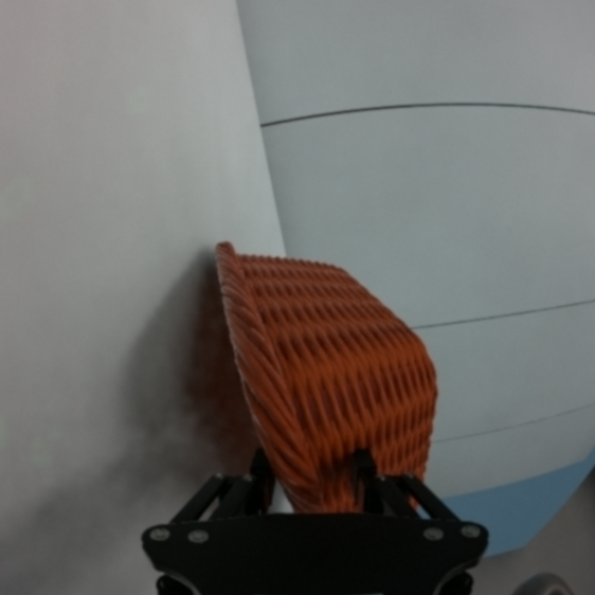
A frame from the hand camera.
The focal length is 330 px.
Could you work out the distance between point (352, 325) and the orange-brown basket at (372, 382), in cm?
3.4
Does the camera see the orange-brown basket at (372, 382) from a shorter distance than point (348, 5)?
yes
What is the distance between the camera and point (319, 503), in cm?
12.0
Find the depth of point (352, 325). Use cm.
15.8
Estimate how far point (201, 281) lies from point (575, 172) in the physical scene. Use cm.
64.0
Tell me how far into the scene point (291, 368) sits, measured from the camera. Use cm.
12.4
Next: depth of point (575, 172) minus depth of point (80, 562). Use cm.
34.4
Point (201, 281) closer than 40 cm to the lens?
yes
